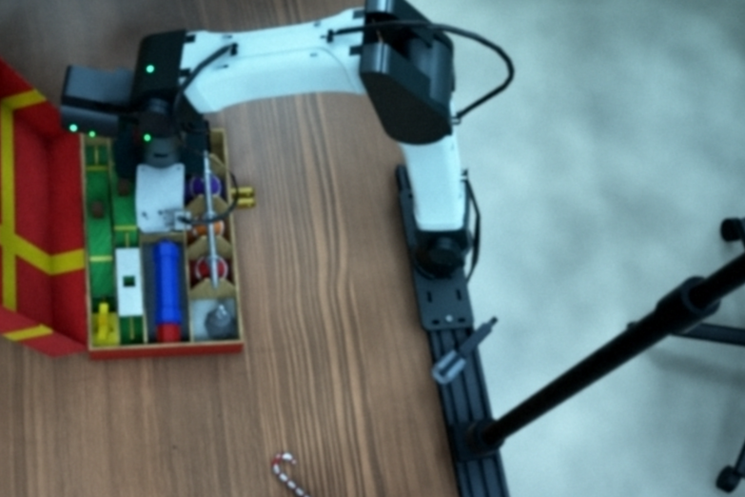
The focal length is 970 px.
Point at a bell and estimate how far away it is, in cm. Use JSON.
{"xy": [220, 318], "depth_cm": 118.0}
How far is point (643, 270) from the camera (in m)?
2.211
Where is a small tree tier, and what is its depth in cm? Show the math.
Location: (128, 295)
Edges: (126, 230), (132, 338)
Apparent size = √((132 - 126)² + (338 - 230)²) = 108 px
True size ≈ 13.7 cm
Distance from the camera = focal length · true size / apparent size = 970 · 13.7 / 108 = 123.0 cm
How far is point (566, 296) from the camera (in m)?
2.158
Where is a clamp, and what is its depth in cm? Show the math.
Location: (445, 375)
Edges: (435, 379), (497, 318)
Apparent size = √((497 - 435)² + (379 - 318)²) = 87 px
True size ≈ 11.4 cm
Distance from the camera = focal length · true size / apparent size = 970 · 11.4 / 87 = 127.1 cm
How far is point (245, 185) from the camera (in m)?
1.287
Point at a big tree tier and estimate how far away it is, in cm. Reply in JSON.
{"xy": [96, 261], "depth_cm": 118.3}
